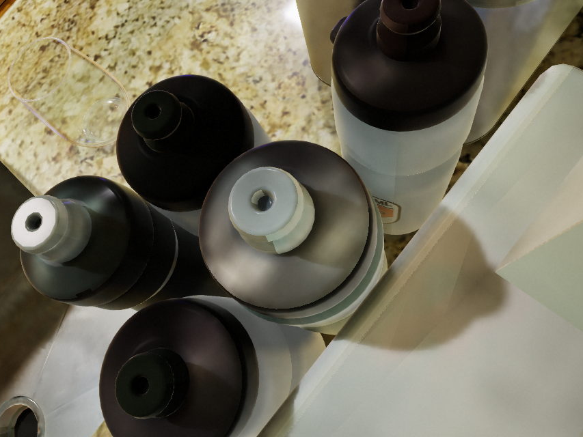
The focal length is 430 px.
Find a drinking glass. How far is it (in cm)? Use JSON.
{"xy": [50, 61], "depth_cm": 42.7}
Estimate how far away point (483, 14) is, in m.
0.219
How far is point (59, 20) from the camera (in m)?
0.547
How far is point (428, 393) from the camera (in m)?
0.159
